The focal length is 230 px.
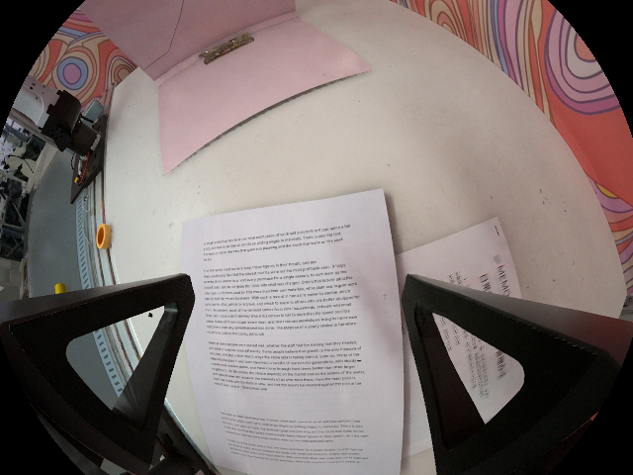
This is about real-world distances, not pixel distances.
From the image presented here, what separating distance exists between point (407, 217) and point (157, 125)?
38.1 cm

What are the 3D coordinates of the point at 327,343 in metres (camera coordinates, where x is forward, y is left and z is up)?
(0.178, -0.010, -0.090)

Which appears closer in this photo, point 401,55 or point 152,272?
point 152,272

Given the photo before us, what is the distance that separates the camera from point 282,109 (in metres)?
0.24

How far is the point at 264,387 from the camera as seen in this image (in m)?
0.17

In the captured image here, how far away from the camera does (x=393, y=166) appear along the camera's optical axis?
0.689ft

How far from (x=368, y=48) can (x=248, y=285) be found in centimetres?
36.1

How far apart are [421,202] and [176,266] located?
0.853 feet

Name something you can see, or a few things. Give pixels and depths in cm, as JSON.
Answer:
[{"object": "orange tape ring", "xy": [103, 243], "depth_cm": 22.6}]

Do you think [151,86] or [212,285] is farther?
[151,86]

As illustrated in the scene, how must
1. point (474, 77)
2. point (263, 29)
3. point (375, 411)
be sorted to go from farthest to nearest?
point (263, 29), point (474, 77), point (375, 411)

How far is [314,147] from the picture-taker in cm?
22.4

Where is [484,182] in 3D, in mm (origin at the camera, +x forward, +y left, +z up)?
(196, -181, 59)

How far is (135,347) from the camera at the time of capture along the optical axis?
0.21m

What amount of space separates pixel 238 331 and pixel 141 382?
0.15 m

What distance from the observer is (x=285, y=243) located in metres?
0.20

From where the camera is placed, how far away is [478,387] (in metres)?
0.15

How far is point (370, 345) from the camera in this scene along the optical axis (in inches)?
6.65
